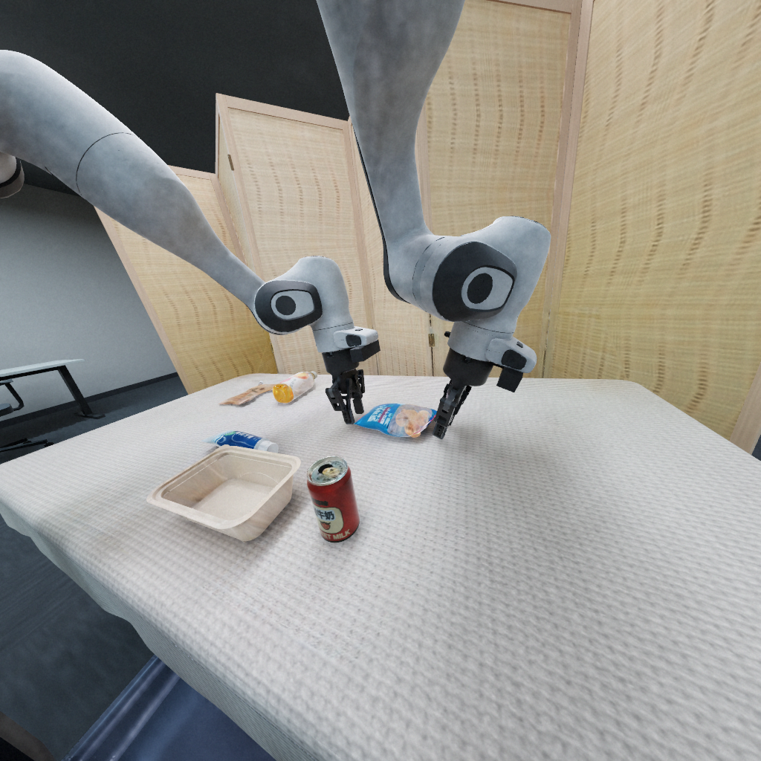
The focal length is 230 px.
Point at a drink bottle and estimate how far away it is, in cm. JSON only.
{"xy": [293, 388], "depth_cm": 72.6}
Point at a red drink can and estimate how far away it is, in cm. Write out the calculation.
Pixel: (325, 485)
Endpoints: (312, 504), (355, 494)
Size in pixels = √((355 - 312)² + (504 - 494)²) = 44 px
Actual size ≈ 5.0 cm
Depth = focal length × actual size / size in pixels = 230 × 5.0 / 44 = 26.1 cm
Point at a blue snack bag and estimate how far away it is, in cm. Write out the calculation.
Pixel: (400, 422)
Endpoints: (358, 418), (430, 421)
Size in pixels = √((430 - 358)² + (421 - 418)²) = 72 px
Actual size ≈ 15.6 cm
Depth = focal length × actual size / size in pixels = 230 × 15.6 / 72 = 49.8 cm
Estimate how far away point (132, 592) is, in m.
0.259
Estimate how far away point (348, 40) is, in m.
0.163
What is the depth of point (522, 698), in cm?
16.0
